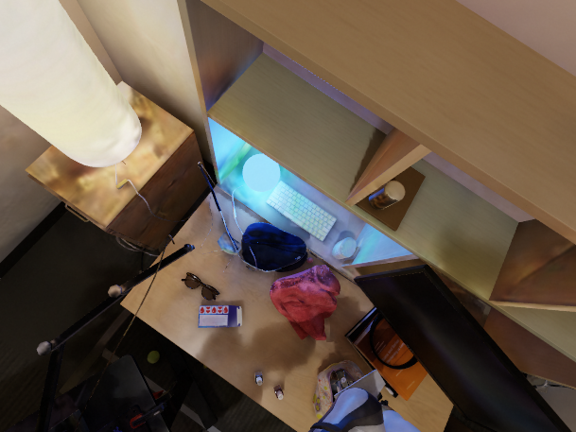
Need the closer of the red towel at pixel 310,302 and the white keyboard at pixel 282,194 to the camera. The red towel.
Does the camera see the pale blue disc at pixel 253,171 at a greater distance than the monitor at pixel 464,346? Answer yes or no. Yes.
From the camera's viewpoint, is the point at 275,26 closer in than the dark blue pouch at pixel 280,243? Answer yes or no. Yes.
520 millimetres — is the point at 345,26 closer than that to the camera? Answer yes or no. Yes.
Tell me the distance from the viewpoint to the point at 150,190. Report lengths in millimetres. ~1123 millimetres.
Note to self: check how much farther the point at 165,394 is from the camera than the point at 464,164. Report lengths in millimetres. ~531 millimetres.
